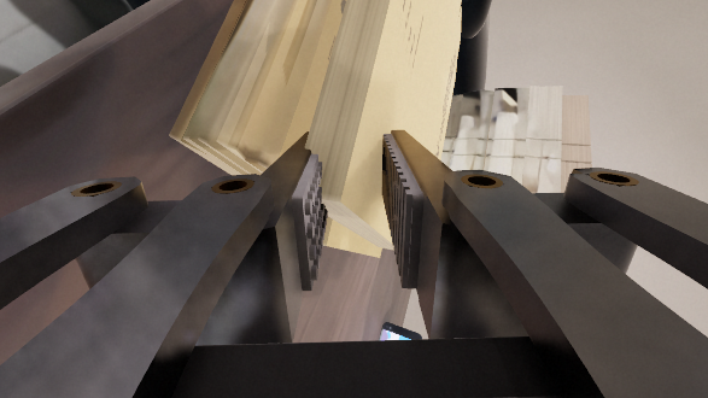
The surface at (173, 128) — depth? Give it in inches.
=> Around 5.9 inches.
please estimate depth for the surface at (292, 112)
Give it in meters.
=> Around 0.152 meters.
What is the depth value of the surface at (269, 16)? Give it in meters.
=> Around 0.161 meters.
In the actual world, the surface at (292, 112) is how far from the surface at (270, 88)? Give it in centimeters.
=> Around 1.5 centimeters.
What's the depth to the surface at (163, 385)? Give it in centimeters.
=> Around 2.1 centimeters.
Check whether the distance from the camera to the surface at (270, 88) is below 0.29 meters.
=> Yes.
